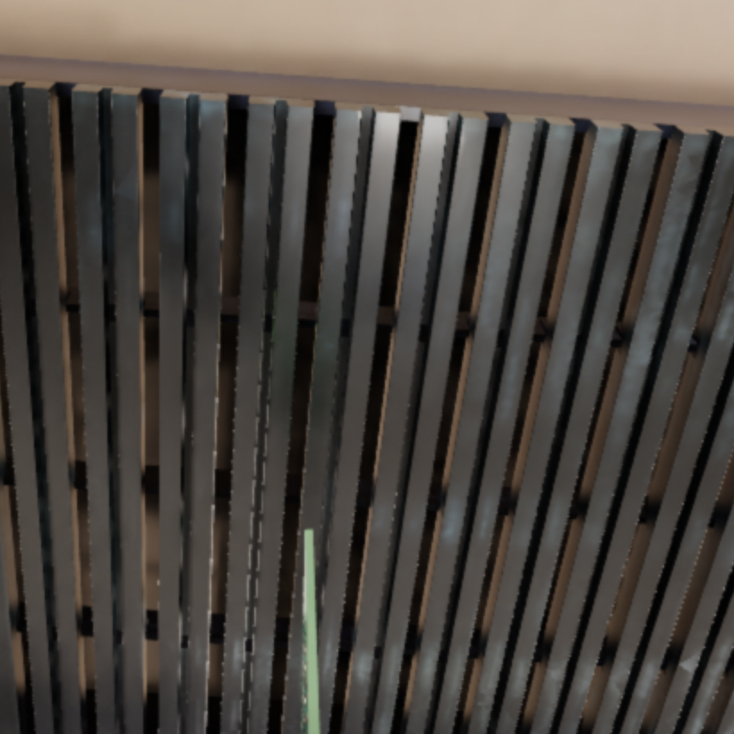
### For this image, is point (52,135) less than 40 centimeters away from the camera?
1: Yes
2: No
1: Yes

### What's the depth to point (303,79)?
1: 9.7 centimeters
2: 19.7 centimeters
2: 19.7 centimeters

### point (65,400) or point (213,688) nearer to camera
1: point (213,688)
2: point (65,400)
2: point (65,400)

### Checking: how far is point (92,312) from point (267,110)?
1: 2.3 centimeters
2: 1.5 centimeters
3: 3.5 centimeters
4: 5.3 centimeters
4: 5.3 centimeters

